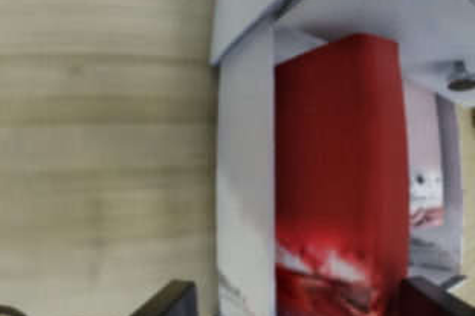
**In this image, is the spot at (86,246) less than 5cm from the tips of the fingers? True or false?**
false

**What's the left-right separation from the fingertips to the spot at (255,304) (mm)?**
14mm left

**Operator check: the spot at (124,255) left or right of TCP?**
left

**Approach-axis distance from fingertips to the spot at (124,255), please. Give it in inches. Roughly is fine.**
approximately 1in

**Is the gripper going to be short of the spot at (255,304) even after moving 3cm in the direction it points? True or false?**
false

